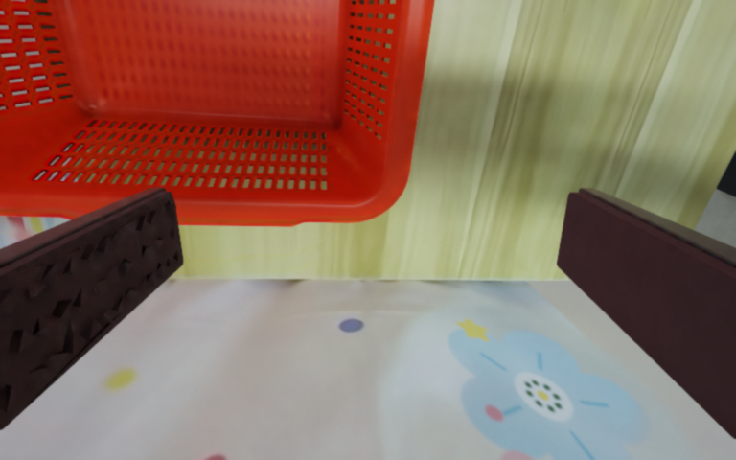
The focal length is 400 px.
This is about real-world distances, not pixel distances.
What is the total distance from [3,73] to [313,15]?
19.7 cm

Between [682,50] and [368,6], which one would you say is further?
[682,50]

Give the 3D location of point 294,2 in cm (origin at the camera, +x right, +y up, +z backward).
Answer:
(-5.3, 16.4, -28.7)

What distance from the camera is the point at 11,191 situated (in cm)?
22.8

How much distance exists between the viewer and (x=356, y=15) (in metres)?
0.272

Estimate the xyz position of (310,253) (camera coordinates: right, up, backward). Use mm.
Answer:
(-57, -23, -389)

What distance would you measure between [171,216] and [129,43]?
0.263m

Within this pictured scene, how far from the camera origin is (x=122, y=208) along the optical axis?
81 mm

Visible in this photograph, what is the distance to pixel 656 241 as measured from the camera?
6.5cm

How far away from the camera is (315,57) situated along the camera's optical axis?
305 millimetres

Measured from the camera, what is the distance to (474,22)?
12.14 inches

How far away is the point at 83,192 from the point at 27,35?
111 millimetres

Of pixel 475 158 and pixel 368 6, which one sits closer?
pixel 368 6

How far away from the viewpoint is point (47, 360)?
2.34 inches

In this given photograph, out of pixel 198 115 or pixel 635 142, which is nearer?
pixel 198 115

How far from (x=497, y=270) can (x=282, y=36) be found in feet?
0.996

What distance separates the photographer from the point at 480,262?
0.417 m

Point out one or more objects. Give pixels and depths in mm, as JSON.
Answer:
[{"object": "red plastic basket", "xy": [232, 83], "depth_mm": 308}]
